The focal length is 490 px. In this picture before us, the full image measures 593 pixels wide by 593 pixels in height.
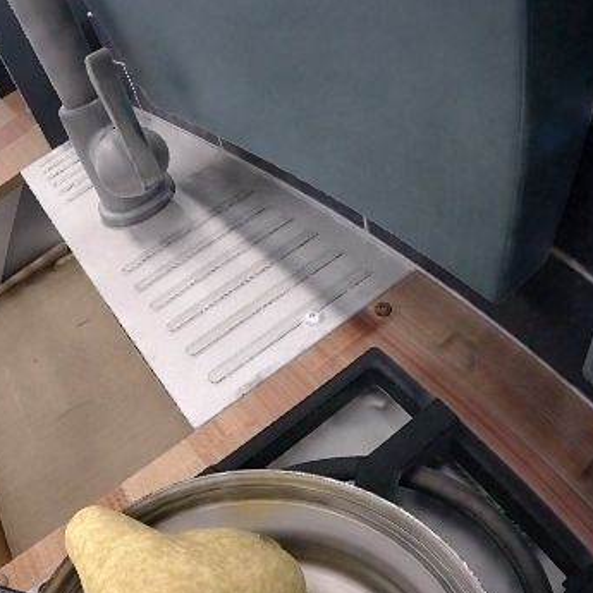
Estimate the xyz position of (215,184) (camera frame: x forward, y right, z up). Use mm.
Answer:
(277, -45, 66)

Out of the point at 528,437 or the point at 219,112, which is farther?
the point at 219,112

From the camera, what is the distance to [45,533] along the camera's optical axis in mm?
238

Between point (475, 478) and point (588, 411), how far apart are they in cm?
5.8

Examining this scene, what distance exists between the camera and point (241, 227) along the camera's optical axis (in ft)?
0.804

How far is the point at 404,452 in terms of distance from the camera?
4.71 inches

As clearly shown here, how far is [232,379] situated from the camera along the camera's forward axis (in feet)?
0.602

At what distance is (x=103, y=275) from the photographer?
24.1 cm

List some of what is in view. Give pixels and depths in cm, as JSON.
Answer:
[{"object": "tap lever", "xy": [143, 152], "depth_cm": 21.1}]

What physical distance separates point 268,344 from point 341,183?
0.231ft

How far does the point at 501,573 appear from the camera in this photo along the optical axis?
11.1cm

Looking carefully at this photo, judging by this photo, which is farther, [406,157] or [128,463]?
[128,463]

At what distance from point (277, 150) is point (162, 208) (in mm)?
114

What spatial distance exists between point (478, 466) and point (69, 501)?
242 millimetres

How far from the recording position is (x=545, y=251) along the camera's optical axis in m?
0.131

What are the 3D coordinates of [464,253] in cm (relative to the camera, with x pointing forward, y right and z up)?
(12.8, 4.6, 1.3)

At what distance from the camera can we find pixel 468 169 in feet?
0.345

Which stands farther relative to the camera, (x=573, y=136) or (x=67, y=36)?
(x=67, y=36)
